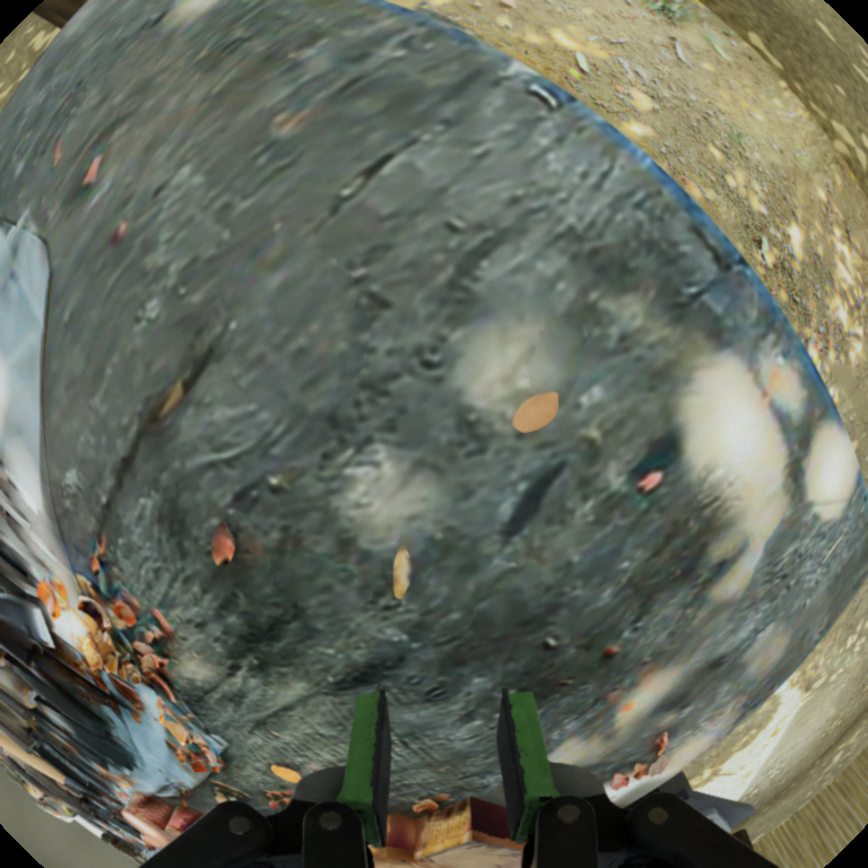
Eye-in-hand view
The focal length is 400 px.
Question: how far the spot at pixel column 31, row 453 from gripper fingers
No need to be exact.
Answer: 0.24 metres.

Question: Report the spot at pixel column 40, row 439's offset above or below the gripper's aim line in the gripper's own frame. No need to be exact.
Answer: Up 0.07 metres.

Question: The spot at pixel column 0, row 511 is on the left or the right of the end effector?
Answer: Left.

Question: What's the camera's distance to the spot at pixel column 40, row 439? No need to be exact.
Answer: 0.14 metres.

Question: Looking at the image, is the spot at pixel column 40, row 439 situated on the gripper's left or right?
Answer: Left.

